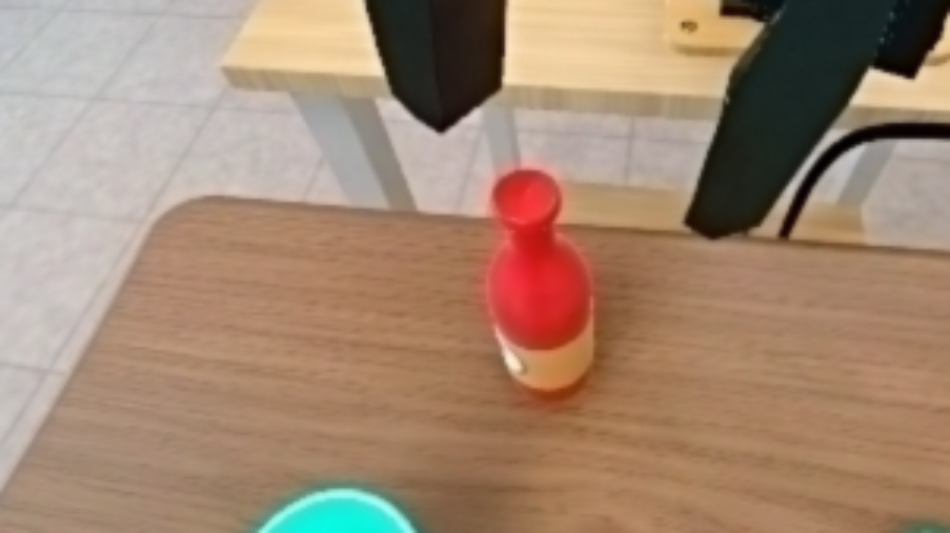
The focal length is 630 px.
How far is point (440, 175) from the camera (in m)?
1.210
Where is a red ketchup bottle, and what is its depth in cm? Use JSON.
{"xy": [528, 298], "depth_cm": 17.2}
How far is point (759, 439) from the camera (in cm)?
21.7
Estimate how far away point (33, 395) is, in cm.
101.3
